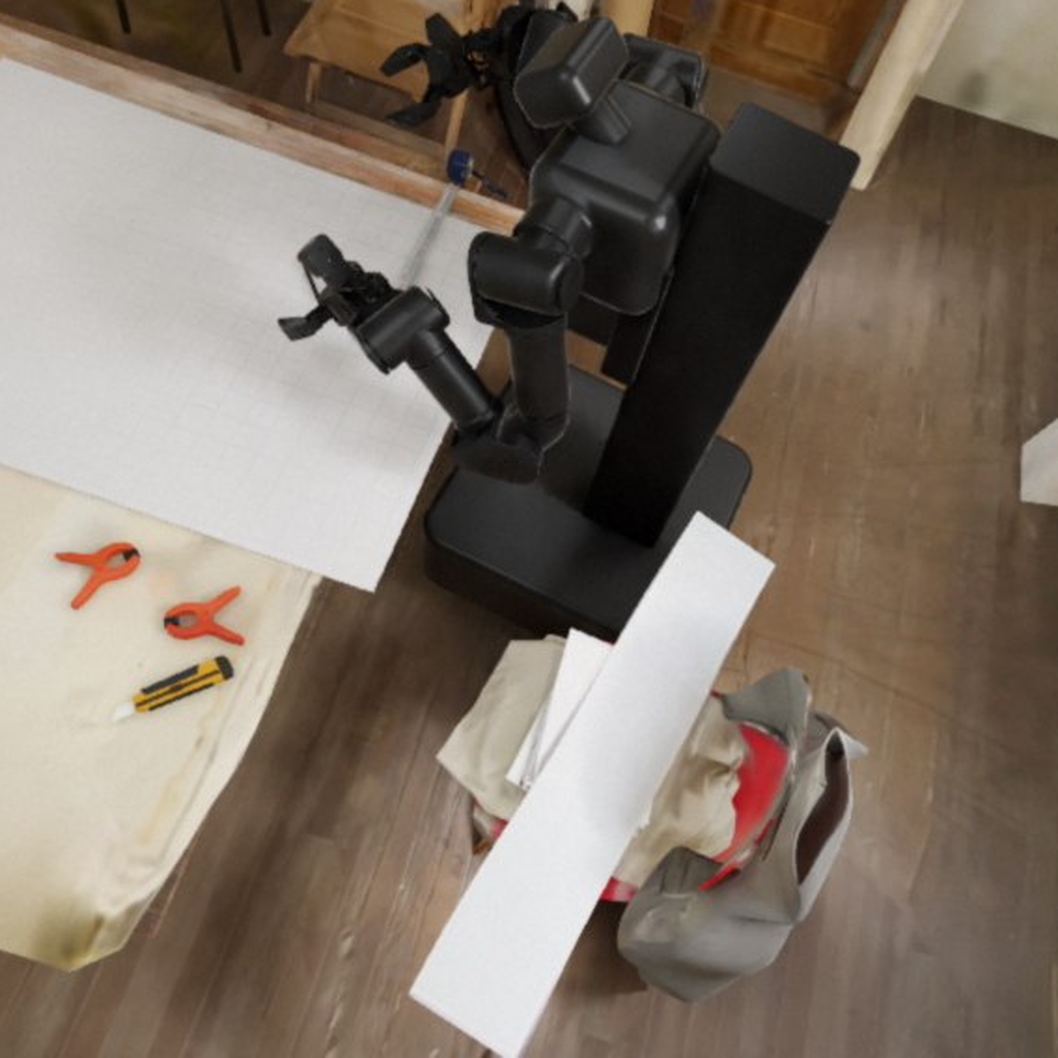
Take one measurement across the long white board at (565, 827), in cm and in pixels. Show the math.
True size ~ 99.4 cm
Edge pixels: (462, 1029), (721, 526)
Apparent size = sqrt((721 - 462)**2 + (1029 - 526)**2) = 566 px
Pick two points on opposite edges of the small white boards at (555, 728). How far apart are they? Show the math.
True size ~ 27.2 cm
Edge pixels: (534, 781), (591, 640)
Apparent size = sqrt((591 - 534)**2 + (781 - 640)**2) = 152 px
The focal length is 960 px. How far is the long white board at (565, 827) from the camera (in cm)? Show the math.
Distance from the camera = focal length * true size / apparent size = 960 * 99.4 / 566 = 168.6 cm
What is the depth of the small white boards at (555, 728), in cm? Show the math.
Distance from the camera = focal length * true size / apparent size = 960 * 27.2 / 152 = 171.8 cm
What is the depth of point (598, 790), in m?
1.663
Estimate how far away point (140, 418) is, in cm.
159.7
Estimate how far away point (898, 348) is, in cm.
293.8
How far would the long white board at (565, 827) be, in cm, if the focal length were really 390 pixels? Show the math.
Distance from the camera = focal length * true size / apparent size = 390 * 99.4 / 566 = 68.5 cm
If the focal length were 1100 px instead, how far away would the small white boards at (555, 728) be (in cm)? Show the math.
Distance from the camera = focal length * true size / apparent size = 1100 * 27.2 / 152 = 196.8 cm
